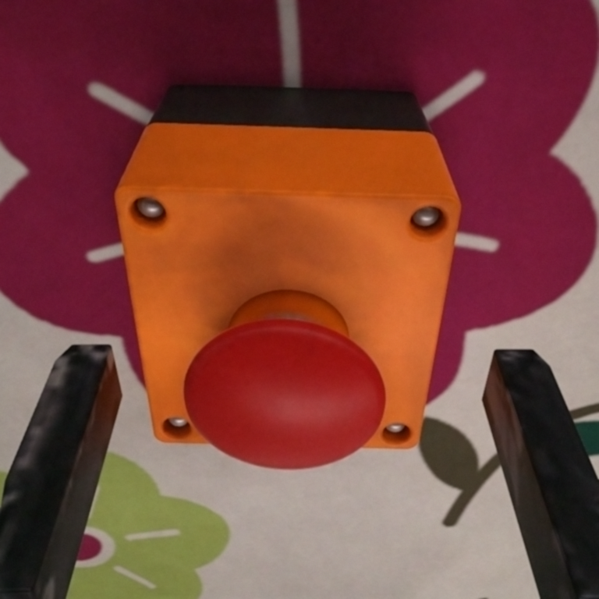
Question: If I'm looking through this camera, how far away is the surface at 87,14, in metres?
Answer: around 0.173m

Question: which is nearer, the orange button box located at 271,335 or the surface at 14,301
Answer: the orange button box located at 271,335

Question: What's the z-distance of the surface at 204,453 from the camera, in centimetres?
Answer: around 27.9cm

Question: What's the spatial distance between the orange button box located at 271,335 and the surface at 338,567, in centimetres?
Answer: around 23.4cm

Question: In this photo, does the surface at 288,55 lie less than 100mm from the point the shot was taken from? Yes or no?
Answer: no

